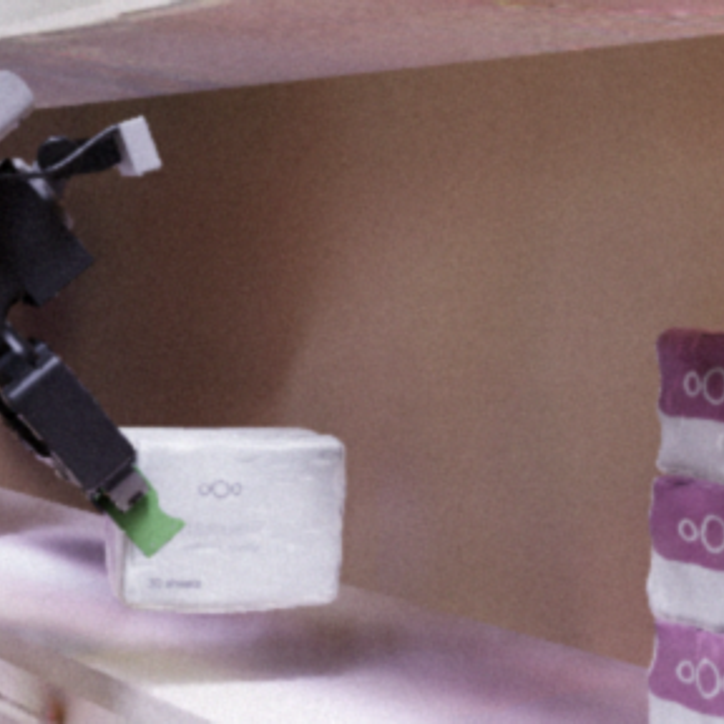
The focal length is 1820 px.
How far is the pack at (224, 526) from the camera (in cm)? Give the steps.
Physical size ~ 8.2 cm
Opposite edges: (224, 430), (224, 610)
Apparent size = 610 - 430 = 180 px
Distance = focal length * physical size / apparent size = 1820 * 8.2 / 180 = 82.9 cm
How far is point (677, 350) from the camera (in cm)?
73.0
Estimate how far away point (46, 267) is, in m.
0.787
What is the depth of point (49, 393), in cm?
74.8
